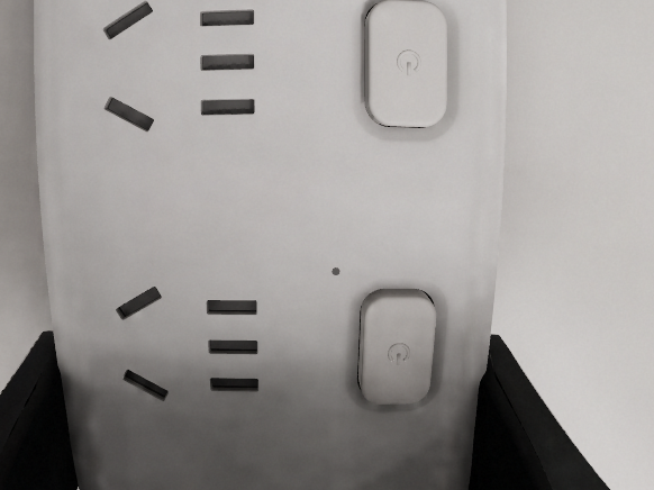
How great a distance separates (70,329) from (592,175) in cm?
13.4

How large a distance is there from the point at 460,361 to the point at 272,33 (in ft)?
0.185

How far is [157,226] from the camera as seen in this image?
8.4 centimetres

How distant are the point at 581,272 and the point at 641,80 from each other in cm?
5.7

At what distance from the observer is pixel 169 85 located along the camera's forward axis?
3.14 inches

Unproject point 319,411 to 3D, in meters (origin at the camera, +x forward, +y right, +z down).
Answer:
(0.091, -0.001, 0.026)

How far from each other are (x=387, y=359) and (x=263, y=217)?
28mm

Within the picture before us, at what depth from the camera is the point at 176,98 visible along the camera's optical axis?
8.0 cm

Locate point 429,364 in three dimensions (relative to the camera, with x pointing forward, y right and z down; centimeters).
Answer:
(8.8, 1.6, 1.8)

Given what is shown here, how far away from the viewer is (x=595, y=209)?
15.4cm

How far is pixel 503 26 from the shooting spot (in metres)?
0.083

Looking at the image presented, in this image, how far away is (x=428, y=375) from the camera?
89mm

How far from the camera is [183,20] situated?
0.256 feet

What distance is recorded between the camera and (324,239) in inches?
3.37
